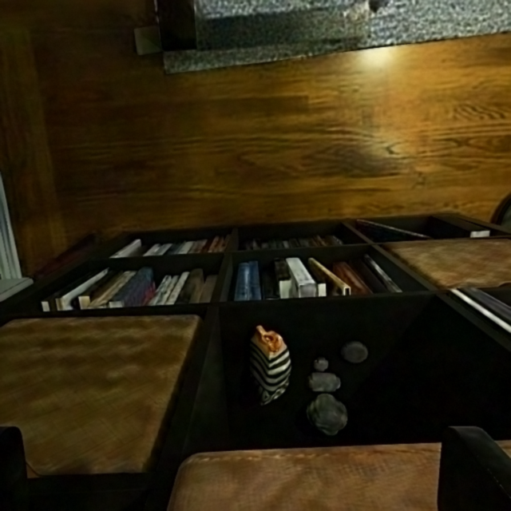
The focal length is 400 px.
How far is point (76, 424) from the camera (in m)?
0.365
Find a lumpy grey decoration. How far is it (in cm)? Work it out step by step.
Position in the image: (320, 410)
Endpoints: (314, 427), (340, 401)
Size in the image = √((340 − 314)² + (427 − 401)²) = 37 px
Real size ≈ 5.9 cm
Depth = focal length × real size / size in the image = 400 × 5.9 / 37 = 63.8 cm
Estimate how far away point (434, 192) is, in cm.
130.9
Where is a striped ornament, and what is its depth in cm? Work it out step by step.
Position in the image: (273, 385)
Endpoints: (270, 330), (270, 401)
Size in the image = 401 − 330 = 71 px
Real size ≈ 10.5 cm
Depth = focal length × real size / size in the image = 400 × 10.5 / 71 = 59.2 cm
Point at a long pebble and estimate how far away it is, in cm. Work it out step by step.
Position in the image: (326, 382)
Endpoints: (306, 381), (340, 383)
Size in the image = √((340 − 306)² + (383 − 381)²) = 34 px
Real size ≈ 5.3 cm
Depth = focal length × real size / size in the image = 400 × 5.3 / 34 = 62.4 cm
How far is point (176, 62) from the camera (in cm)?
120.6
